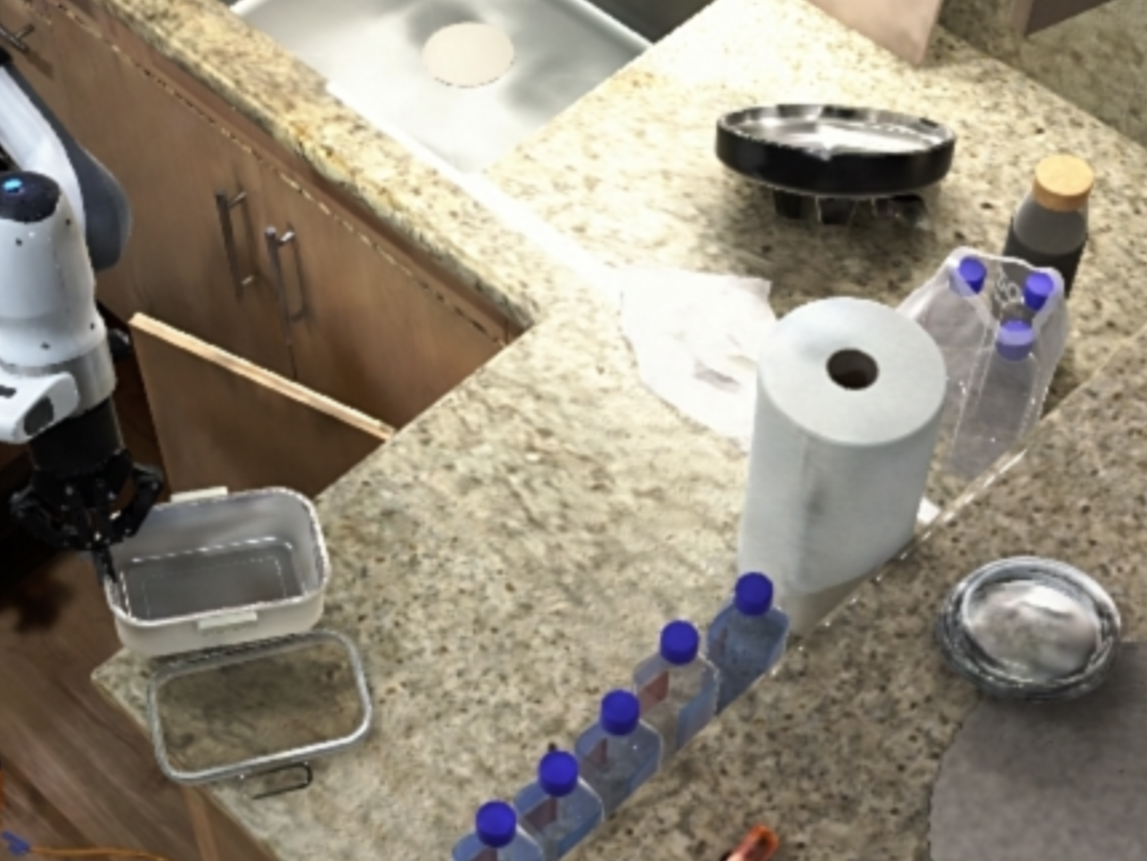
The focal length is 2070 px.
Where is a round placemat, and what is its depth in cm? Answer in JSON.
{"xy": [1084, 859], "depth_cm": 157.4}
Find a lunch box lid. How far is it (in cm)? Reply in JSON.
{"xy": [204, 725], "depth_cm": 179.5}
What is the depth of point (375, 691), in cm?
182.1
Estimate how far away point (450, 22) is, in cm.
252.1
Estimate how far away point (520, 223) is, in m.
2.130
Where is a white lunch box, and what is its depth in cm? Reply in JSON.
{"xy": [239, 573], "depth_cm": 182.9}
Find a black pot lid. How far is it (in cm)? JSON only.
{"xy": [768, 148], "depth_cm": 198.3}
